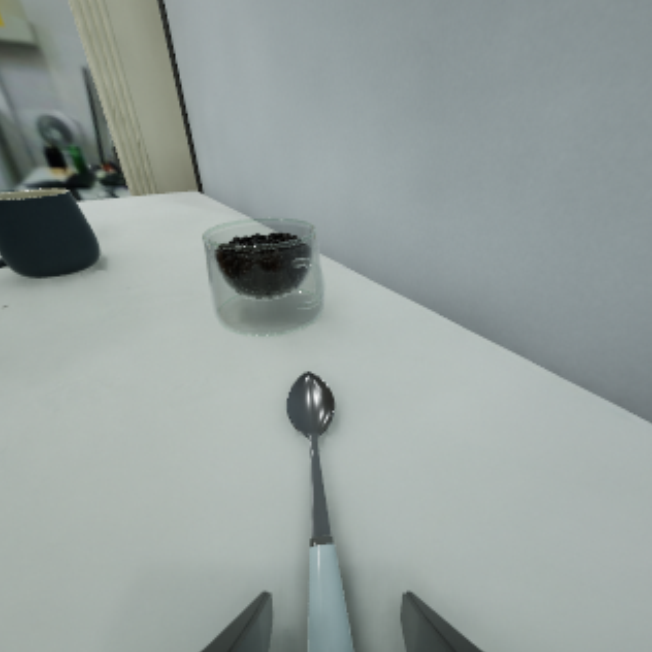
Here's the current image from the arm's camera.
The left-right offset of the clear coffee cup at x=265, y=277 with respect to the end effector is 1.9 in left.
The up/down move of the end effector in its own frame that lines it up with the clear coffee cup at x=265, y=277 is 3.0 in up.
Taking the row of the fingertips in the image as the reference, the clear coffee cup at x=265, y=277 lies above it.
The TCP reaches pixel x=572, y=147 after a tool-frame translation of 5.6 in right, 6.1 in up and 5.8 in forward.
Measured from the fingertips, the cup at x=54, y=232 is 17.5 in away.
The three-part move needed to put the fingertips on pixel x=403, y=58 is 2.4 in right, 9.8 in up and 10.2 in forward.
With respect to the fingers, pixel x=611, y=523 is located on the right.
